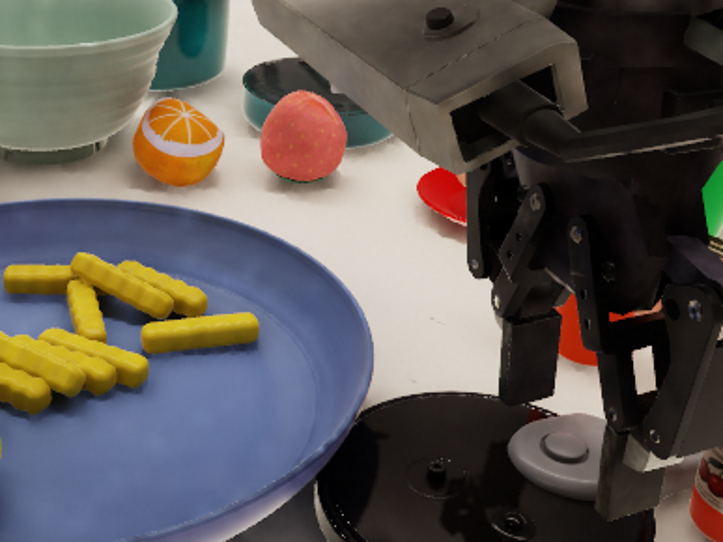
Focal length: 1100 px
Please determine how far apart point (376, 473) and the pinkish red toy fruit at (301, 129) are. Report lengths in centimetres.
=> That's roughly 27.9cm.
Identify the one closer to the camera: the pinkish red toy fruit at (301, 129) or point (411, 496).
=> Going with point (411, 496).
Compare the depth of point (34, 415) and the light green bowl at (23, 81). Which is farther?
=> The light green bowl at (23, 81) is the more distant one.
